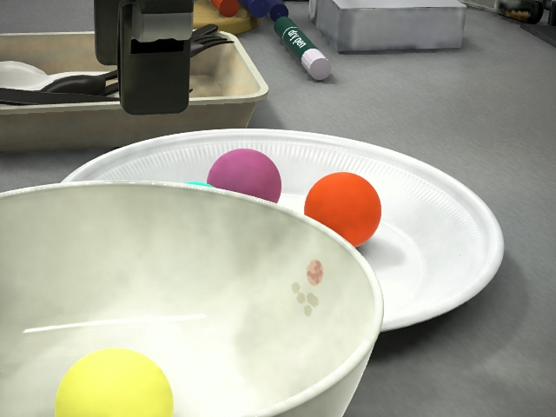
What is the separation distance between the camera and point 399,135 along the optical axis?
2.332 ft

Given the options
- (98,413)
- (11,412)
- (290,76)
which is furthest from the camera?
(290,76)

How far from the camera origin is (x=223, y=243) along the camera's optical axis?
42.8cm

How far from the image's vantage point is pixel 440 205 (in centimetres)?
56.9

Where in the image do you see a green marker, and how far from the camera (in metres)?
(290,29), 0.866 metres

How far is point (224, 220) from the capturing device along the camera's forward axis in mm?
427

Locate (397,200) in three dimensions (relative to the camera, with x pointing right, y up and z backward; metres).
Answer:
(0.066, 0.005, -0.587)

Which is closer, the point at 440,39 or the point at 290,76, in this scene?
the point at 290,76

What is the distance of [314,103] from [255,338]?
1.198 feet

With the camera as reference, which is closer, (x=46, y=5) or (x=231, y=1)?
(x=231, y=1)

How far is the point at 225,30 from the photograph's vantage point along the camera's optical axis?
0.890 meters

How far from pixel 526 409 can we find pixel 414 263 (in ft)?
0.400

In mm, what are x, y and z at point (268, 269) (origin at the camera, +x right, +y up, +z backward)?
(-4, -24, -419)

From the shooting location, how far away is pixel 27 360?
0.410 metres

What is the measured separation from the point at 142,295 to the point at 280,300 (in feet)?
0.194

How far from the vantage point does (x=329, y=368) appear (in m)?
0.379

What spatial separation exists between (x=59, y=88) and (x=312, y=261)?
1.058ft

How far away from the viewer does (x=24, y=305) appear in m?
0.419
